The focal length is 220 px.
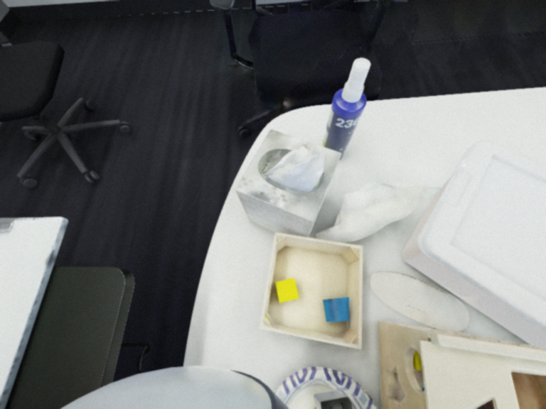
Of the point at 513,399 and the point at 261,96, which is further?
the point at 261,96

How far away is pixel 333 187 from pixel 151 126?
1.513 metres

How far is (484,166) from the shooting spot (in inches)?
11.73

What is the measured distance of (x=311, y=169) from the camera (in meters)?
0.236

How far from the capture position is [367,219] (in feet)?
1.113

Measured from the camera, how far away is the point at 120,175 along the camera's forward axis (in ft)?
4.452

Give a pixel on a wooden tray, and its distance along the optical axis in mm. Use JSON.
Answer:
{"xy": [320, 262], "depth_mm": 374}

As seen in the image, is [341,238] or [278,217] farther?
[341,238]

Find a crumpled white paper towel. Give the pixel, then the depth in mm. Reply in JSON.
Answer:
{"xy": [399, 202], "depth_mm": 334}

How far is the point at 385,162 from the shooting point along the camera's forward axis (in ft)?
1.474

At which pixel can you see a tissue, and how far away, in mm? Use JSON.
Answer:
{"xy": [296, 169], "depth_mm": 218}

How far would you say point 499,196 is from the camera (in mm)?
287

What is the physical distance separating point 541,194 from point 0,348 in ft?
2.049

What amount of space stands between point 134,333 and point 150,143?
1098 millimetres

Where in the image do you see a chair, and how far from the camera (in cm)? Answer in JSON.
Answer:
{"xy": [34, 73], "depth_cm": 99.8}

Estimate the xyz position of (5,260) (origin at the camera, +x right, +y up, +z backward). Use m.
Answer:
(-0.291, -0.061, -0.240)

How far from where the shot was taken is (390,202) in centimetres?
34.3

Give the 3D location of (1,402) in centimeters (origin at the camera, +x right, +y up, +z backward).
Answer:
(-23.7, -17.3, -19.3)

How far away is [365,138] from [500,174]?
0.755 feet

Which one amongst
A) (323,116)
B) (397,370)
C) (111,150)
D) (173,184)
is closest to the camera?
(397,370)

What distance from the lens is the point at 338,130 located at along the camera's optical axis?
0.369m
